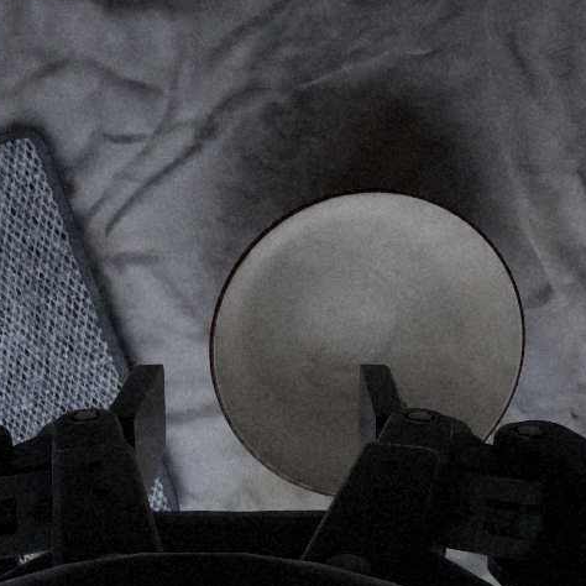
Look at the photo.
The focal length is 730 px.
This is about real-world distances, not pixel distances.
<question>Measure the point at column 573, row 490 to the point at column 523, row 94, straight line.</question>
<answer>~0.222 m</answer>
<question>Is the point at column 523, row 94 nearer the camera than the point at column 89, row 414, or is it the reverse?</question>
<answer>the point at column 89, row 414</answer>
<question>How far apart are the point at column 377, row 66 and the point at column 89, row 414 in real space, point to point?</question>
<answer>~0.209 m</answer>
<question>Which object lies further away from the lens, the point at column 377, row 66 or the point at column 573, row 490?</question>
<answer>the point at column 377, row 66</answer>
<question>Depth to the point at column 25, row 220, please.</question>
<answer>~0.285 m</answer>
<question>Give the depth of the point at column 66, row 251 relative to the camera.</question>
<answer>~0.288 m</answer>
